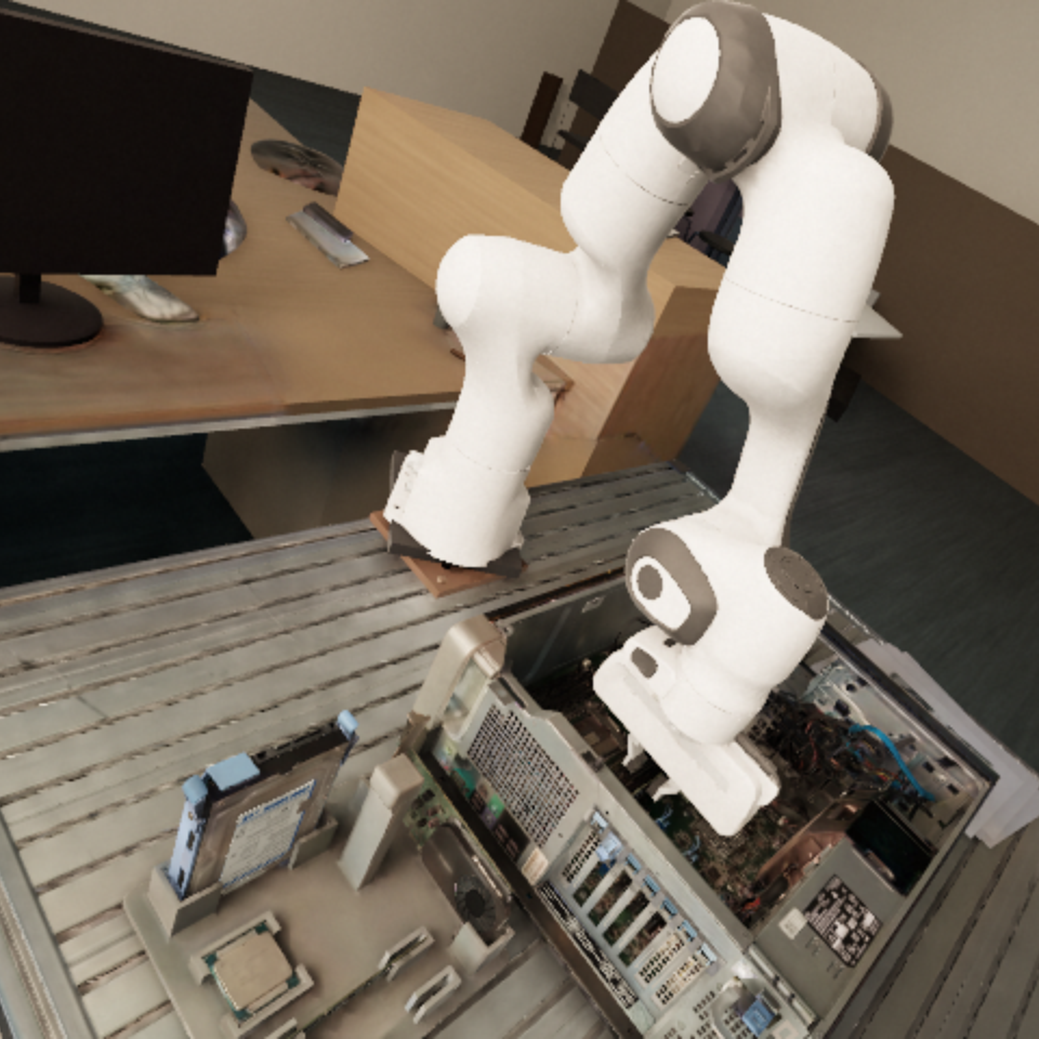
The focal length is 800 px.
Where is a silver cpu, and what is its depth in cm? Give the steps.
Position in the image: (262, 975)
Edge pixels: (232, 941), (270, 1004)
Size in the image = sqrt((270 - 232)**2 + (1004 - 941)**2) = 74 px
Physical size ~ 5.2 cm
Depth = focal length * physical size / size in the image = 800 * 5.2 / 74 = 56.2 cm
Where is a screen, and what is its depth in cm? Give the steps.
Position in the image: (7, 156)
Edge pixels: (23, 345), (82, 28)
Size in the image = sqrt((82 - 23)**2 + (345 - 28)**2) = 322 px
Physical size ~ 42.6 cm
Depth = focal length * physical size / size in the image = 800 * 42.6 / 322 = 105.8 cm
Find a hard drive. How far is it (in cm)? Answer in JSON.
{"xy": [243, 793], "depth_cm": 52.2}
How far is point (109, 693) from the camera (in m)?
0.700
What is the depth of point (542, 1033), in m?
0.631
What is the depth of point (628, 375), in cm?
172.1
